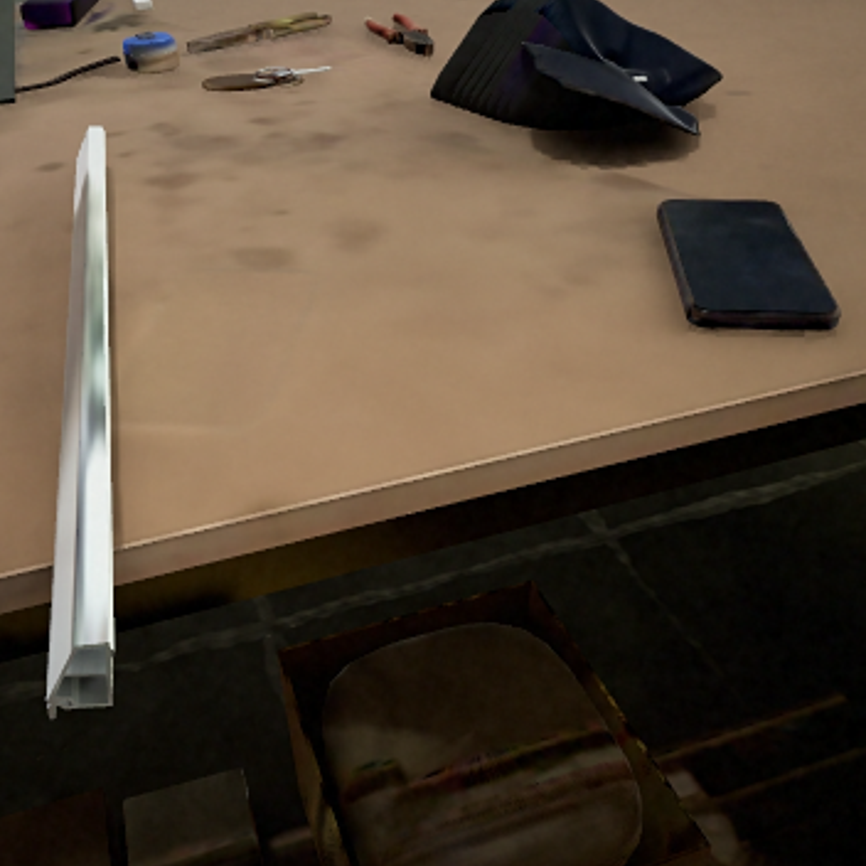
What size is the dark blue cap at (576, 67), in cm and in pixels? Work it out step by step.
Real size ≈ 17.6 cm
Edge pixels: (467, 31), (686, 104)
Apparent size = √((686 - 467)² + (104 - 31)²) = 231 px
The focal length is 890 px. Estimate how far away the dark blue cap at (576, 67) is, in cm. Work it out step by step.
Depth = focal length × real size / apparent size = 890 × 17.6 / 231 = 67.8 cm
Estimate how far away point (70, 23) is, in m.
1.003
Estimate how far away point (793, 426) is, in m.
0.432
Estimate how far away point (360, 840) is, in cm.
76.7
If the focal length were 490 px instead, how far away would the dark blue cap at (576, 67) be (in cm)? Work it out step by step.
Depth = focal length × real size / apparent size = 490 × 17.6 / 231 = 37.3 cm
